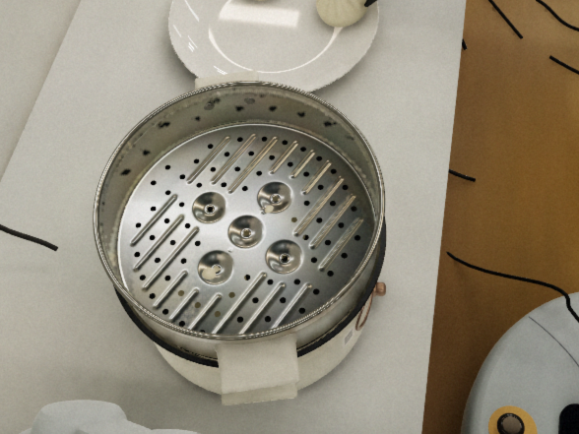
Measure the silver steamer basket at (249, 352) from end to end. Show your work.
Real size ≈ 29.9 cm
Endpoints: (149, 326), (344, 114)
Apparent size = √((344 − 149)² + (326 − 114)²) = 288 px
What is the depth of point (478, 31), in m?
2.166
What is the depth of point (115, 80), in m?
1.197
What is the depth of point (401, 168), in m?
1.084
